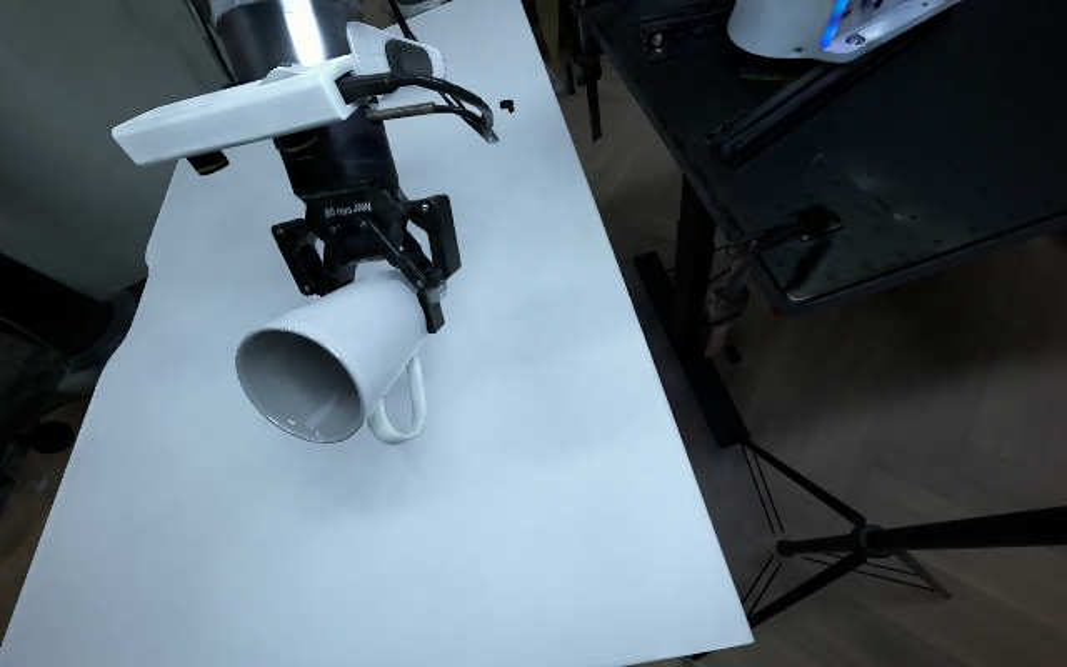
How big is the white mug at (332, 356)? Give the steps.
True span ~ 12.4 cm
Edges: (236, 354), (420, 358)
Span in pixels = sqrt((420 - 236)**2 + (358 - 354)**2) = 184 px
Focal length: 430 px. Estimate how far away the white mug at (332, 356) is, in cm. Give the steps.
Depth = focal length * true span / span in pixels = 430 * 12.4 / 184 = 29.0 cm
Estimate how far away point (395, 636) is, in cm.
39.2
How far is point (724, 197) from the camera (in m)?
0.442
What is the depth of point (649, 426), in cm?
42.0
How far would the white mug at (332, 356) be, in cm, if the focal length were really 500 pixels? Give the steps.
Depth = focal length * true span / span in pixels = 500 * 12.4 / 184 = 33.7 cm
